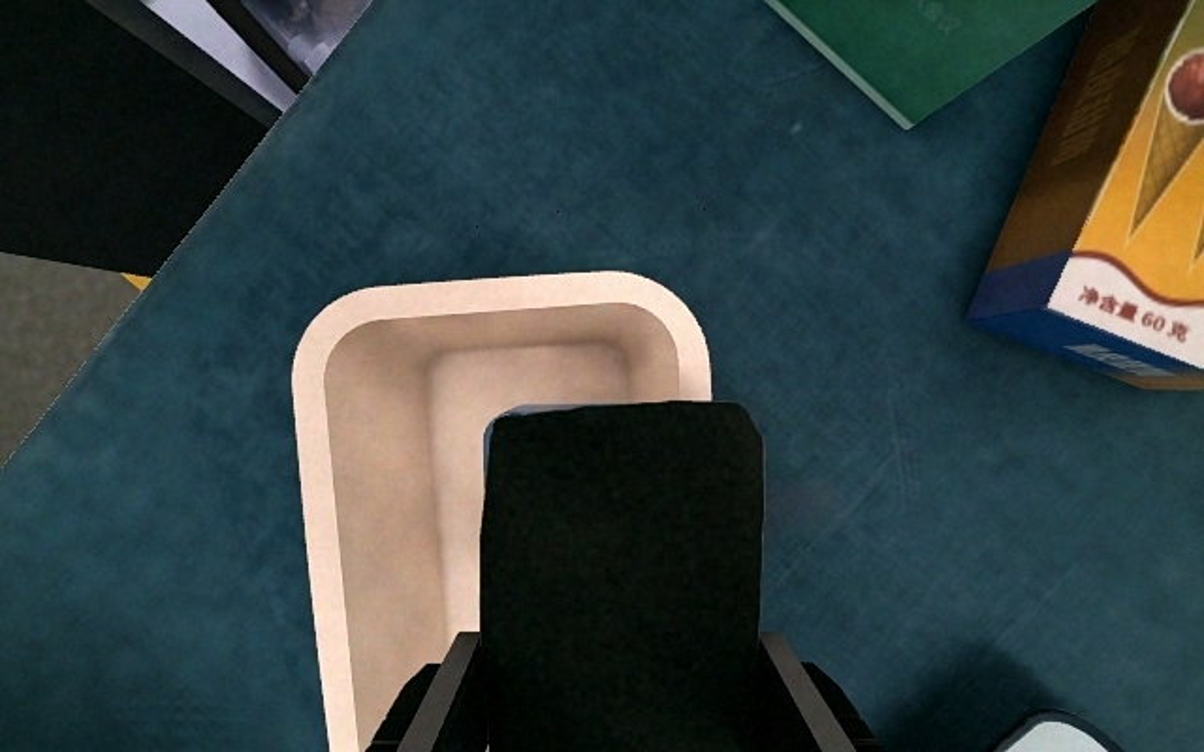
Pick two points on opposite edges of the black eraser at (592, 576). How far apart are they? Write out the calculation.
Real span ≈ 5.3 cm
Opposite edges: (479, 576), (761, 576)
Span in the image = 761 - 479 = 282 px
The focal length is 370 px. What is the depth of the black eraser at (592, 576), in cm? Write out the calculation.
Distance = focal length × real span / span in the image = 370 × 5.3 / 282 = 7.0 cm
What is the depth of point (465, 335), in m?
0.13
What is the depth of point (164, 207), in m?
0.24
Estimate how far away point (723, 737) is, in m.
0.07
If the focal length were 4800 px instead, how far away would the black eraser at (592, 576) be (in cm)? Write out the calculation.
Distance = focal length × real span / span in the image = 4800 × 5.3 / 282 = 90.2 cm
